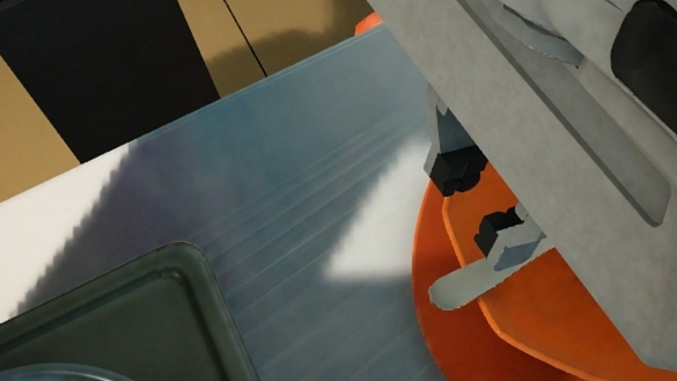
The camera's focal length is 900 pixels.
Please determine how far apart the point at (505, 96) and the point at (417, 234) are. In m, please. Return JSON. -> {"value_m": 0.184}
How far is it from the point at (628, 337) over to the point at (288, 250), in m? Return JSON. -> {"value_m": 0.265}
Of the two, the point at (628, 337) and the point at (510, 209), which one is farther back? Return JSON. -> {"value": "point at (510, 209)"}
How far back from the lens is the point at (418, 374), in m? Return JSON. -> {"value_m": 0.457}
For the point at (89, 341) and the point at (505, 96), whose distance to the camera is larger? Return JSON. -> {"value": "point at (89, 341)"}
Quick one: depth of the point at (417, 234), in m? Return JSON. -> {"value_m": 0.461}
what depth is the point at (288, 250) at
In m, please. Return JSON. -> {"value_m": 0.503}
